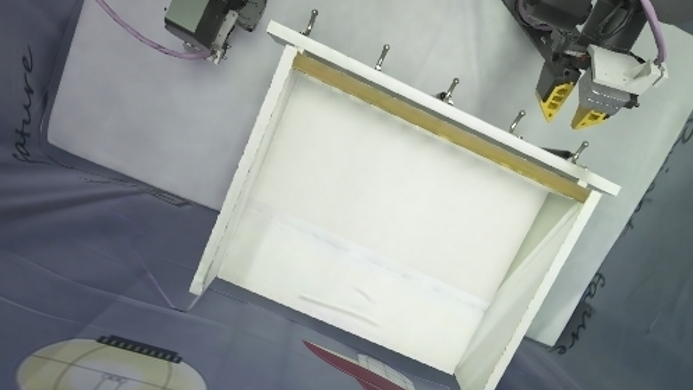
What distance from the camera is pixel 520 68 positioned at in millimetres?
823

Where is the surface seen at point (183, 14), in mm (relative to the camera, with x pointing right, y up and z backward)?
(-183, 203, -546)

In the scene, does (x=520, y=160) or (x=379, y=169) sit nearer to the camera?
(x=520, y=160)

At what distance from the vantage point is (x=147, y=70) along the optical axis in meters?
0.82

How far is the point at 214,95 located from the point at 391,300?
494mm

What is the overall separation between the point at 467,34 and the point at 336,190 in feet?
1.50

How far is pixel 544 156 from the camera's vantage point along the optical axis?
463 millimetres

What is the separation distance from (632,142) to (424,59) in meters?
0.41

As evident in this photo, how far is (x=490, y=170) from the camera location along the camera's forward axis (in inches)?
20.43

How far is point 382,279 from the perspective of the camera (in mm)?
537

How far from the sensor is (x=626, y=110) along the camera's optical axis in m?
0.84

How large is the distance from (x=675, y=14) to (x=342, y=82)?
1.000ft

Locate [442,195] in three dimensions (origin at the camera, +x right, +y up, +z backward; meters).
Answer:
(0.108, -0.001, -0.522)

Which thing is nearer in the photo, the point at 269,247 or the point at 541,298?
the point at 541,298

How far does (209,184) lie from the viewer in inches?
33.40

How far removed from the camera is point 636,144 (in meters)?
0.85

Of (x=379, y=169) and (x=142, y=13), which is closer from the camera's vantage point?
(x=379, y=169)
